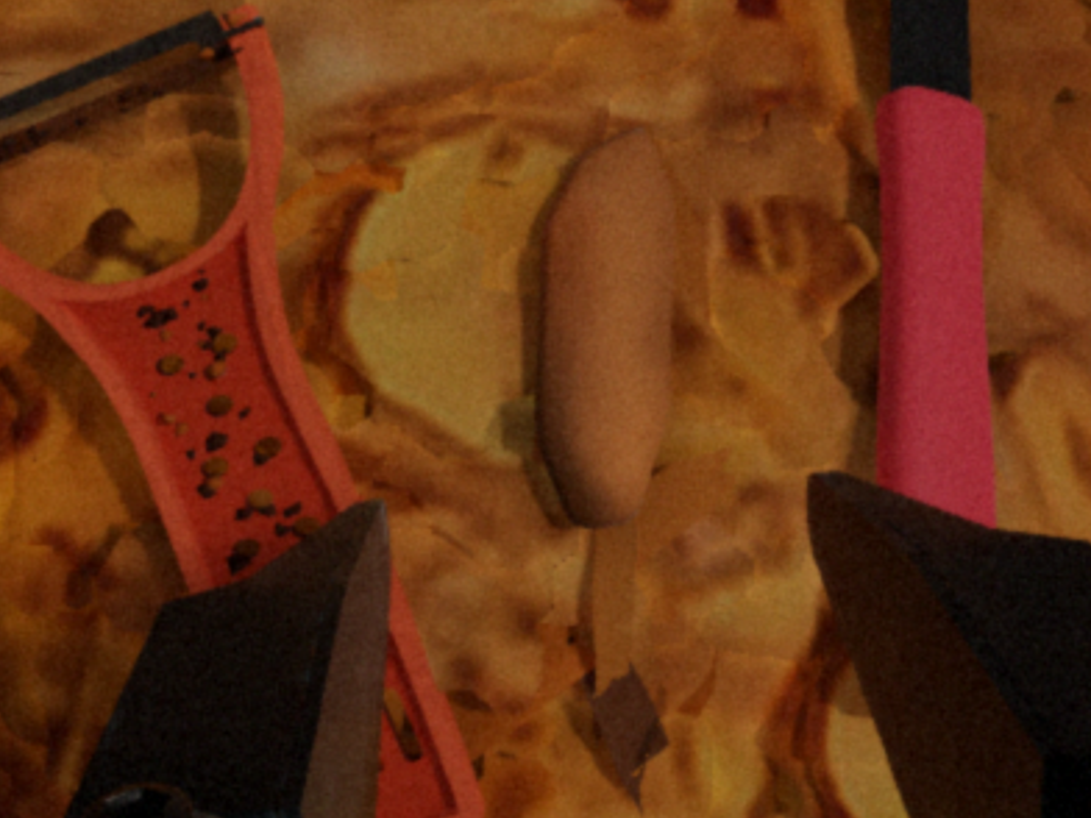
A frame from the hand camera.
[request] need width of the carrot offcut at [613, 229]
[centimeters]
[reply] Looks like 1.9 cm.
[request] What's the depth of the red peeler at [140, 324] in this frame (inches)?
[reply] Roughly 7.9 in from the viewpoint.
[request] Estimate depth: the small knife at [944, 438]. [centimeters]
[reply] It's roughly 21.9 cm from the lens.
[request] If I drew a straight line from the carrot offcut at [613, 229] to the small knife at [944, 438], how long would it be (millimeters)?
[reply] I get 58 mm.
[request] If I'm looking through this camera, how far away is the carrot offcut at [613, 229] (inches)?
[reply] Approximately 8.3 in.
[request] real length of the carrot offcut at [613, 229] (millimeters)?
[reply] Probably 55 mm.
